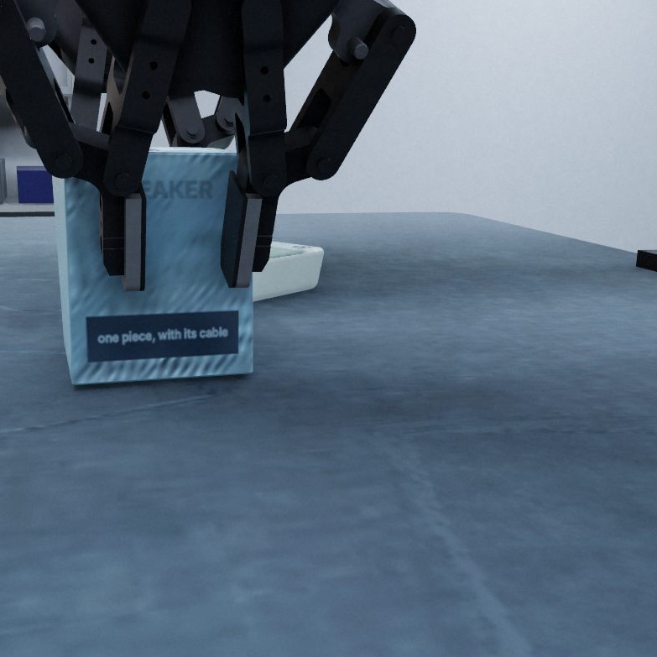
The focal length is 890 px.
The spot at (85, 267) lies at roughly 317 millimetres from the camera.
Between the spot at (19, 33) and the spot at (248, 71), the distance is 66 millimetres.
The distance from the camera to the spot at (272, 120) is 280 millimetres.
Seen from the camera, the spot at (247, 261) lies at a depth of 314 millimetres.
In the comparison between the spot at (19, 33) and the spot at (215, 113), the closer to the camera is the spot at (19, 33).
From the look of it, the spot at (326, 10) is 272 millimetres from the camera.
From the look of it, the spot at (248, 71) is 269 millimetres from the camera.
The spot at (272, 120) and the spot at (326, 10) sit about 36 millimetres from each other.
